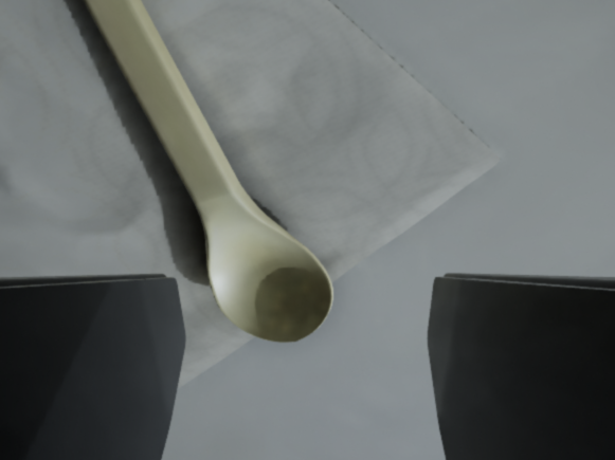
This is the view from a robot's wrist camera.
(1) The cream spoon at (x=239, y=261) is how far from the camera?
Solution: Estimated at 22.9 centimeters.
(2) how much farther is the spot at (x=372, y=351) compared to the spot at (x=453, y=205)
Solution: 4.5 centimeters more distance.
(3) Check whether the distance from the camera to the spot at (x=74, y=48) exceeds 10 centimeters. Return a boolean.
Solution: True
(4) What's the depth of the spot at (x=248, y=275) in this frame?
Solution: I'd estimate 23.4 centimeters.
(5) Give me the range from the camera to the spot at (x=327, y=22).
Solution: It's 18.0 centimeters away.
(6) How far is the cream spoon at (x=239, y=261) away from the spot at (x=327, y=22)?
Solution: That's roughly 8.0 centimeters.
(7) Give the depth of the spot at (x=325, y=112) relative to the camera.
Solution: About 19.7 centimeters.
